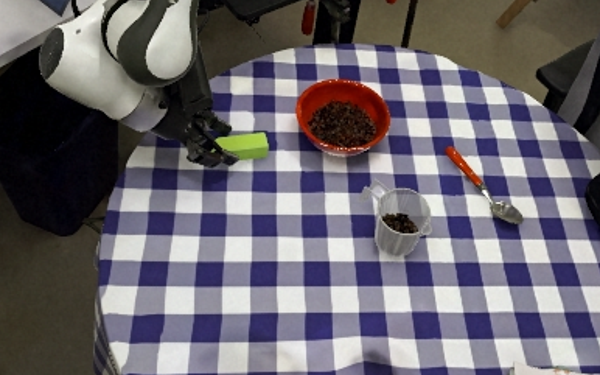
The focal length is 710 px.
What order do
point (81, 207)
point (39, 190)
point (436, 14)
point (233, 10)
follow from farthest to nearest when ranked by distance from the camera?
1. point (436, 14)
2. point (81, 207)
3. point (39, 190)
4. point (233, 10)

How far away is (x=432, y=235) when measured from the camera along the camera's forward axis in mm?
1155

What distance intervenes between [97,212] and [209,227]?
960mm

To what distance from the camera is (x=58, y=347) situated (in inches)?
69.17

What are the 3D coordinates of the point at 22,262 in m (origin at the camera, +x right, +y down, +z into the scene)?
(-0.717, 0.192, 1.882)

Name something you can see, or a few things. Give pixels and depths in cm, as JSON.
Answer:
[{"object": "clear plastic cup", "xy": [412, 206], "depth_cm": 111.6}]

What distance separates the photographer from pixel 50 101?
75.84 inches

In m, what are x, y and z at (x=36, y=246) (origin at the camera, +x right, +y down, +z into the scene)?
(-0.693, 0.154, 1.912)

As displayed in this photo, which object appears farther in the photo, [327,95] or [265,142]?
[327,95]

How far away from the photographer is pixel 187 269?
3.545ft

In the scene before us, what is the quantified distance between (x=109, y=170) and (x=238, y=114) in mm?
814

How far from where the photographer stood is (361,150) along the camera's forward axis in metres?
1.194

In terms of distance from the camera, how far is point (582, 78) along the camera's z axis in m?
1.319

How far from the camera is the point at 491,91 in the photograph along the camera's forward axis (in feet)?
4.477

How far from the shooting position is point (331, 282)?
108.9 cm

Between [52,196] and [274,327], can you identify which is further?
[52,196]

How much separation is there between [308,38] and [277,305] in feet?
5.259

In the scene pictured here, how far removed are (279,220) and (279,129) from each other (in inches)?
7.47
